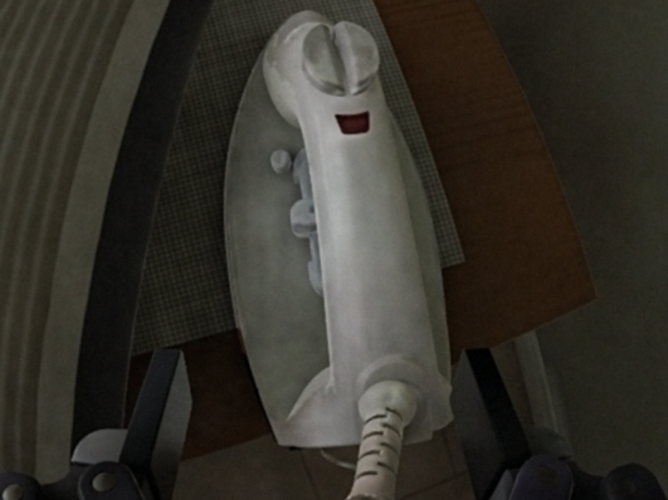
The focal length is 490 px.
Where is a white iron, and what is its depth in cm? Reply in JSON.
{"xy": [336, 295], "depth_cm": 15.7}
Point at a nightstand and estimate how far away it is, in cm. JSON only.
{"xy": [447, 89], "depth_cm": 30.0}
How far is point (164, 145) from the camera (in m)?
0.194
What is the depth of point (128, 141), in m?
0.170
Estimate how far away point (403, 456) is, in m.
0.895
